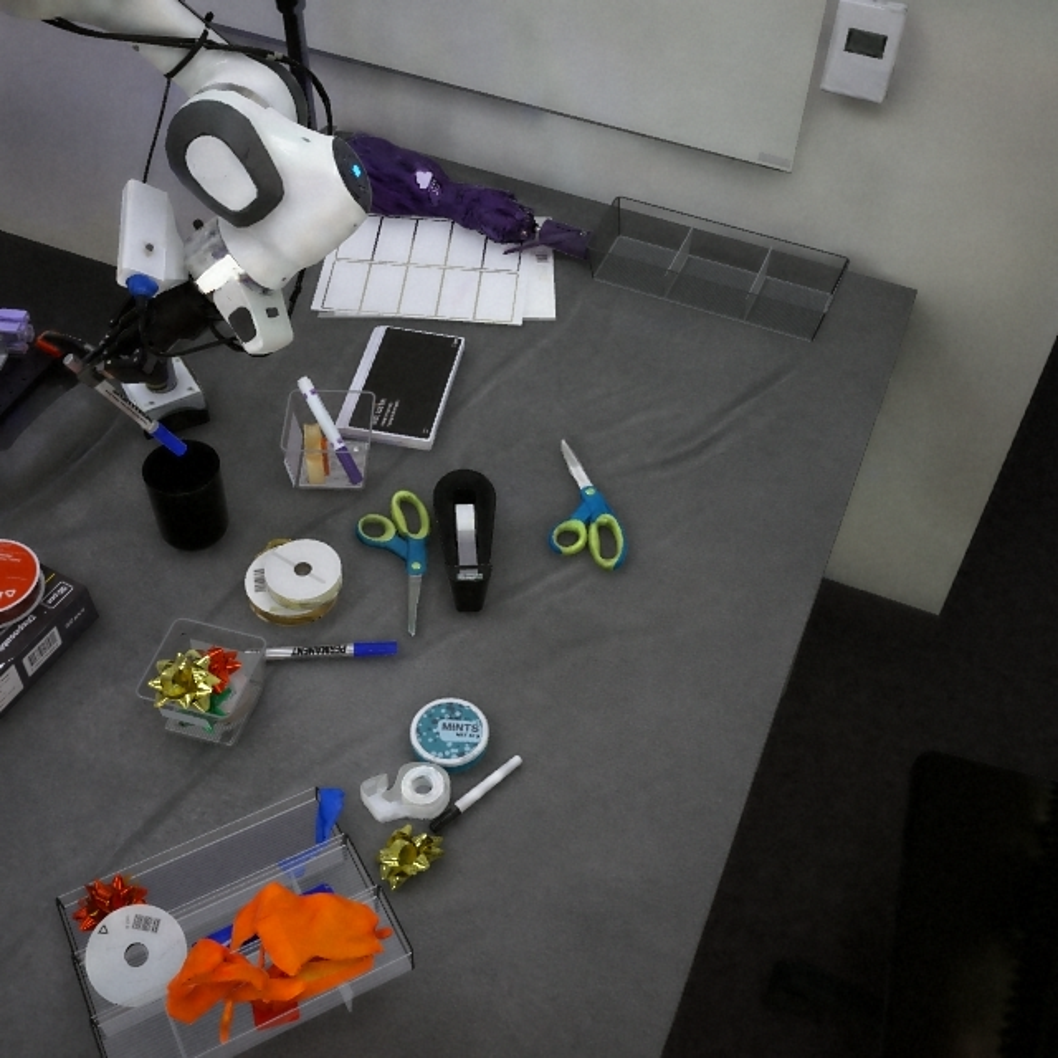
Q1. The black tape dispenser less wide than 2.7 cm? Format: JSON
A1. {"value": false}

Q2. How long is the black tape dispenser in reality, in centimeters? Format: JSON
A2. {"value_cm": 17}

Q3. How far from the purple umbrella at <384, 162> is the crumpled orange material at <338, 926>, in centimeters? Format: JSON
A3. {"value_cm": 115}

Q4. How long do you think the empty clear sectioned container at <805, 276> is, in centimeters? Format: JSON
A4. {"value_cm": 34}

